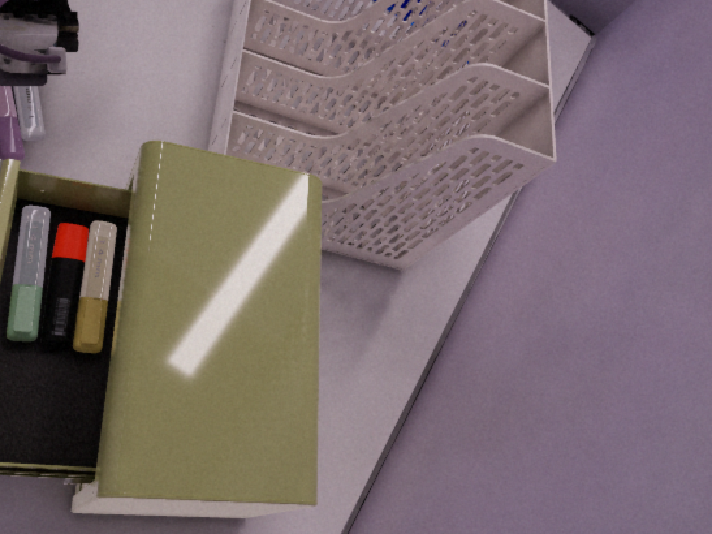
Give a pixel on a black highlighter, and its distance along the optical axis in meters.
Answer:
(60, 298), 0.594 meters

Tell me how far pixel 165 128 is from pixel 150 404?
1.317 ft

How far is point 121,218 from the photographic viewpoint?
0.660 metres

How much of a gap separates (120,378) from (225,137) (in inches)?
12.30

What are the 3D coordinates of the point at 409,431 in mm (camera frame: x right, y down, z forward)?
(58, 181, 795)

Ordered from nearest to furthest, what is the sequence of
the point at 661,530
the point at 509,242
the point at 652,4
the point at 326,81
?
the point at 661,530
the point at 326,81
the point at 509,242
the point at 652,4

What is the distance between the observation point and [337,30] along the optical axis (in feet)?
2.814

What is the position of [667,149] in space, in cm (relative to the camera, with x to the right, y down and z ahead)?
(30.5, -11.6, 71.6)

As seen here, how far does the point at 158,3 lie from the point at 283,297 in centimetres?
48.0

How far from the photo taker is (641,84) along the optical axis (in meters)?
0.908

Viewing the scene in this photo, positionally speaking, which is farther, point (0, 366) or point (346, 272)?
point (346, 272)

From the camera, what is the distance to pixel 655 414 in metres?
0.466

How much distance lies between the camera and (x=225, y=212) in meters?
0.587

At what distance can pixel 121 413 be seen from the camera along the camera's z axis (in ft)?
1.638

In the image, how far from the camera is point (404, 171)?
684 mm

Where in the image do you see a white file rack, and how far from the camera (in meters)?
(508, 52), 0.762 meters

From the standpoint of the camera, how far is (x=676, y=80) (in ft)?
2.681

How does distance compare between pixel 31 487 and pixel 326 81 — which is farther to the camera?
pixel 326 81

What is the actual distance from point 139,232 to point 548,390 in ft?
1.159
